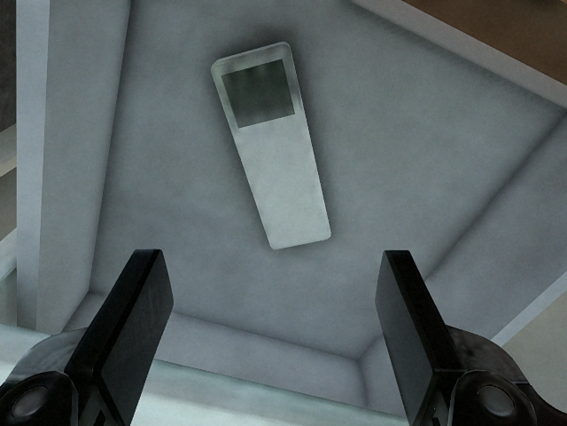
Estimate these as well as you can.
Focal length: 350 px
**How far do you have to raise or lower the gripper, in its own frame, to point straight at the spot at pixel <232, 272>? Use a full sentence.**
The up/down move of the end effector in its own frame that lines it up with the spot at pixel <232, 272> is 11.0 cm down.

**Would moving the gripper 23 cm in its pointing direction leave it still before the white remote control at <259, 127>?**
no

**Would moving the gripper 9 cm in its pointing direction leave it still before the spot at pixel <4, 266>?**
no

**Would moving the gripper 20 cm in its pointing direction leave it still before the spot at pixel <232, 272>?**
no

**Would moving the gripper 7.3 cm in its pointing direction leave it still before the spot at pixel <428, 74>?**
yes

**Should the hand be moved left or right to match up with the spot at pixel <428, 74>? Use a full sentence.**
Relative to the gripper, the spot at pixel <428, 74> is on the right.

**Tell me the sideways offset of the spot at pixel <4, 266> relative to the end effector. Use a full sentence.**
To line the gripper up with the spot at pixel <4, 266>, it needs to move 13.9 cm left.

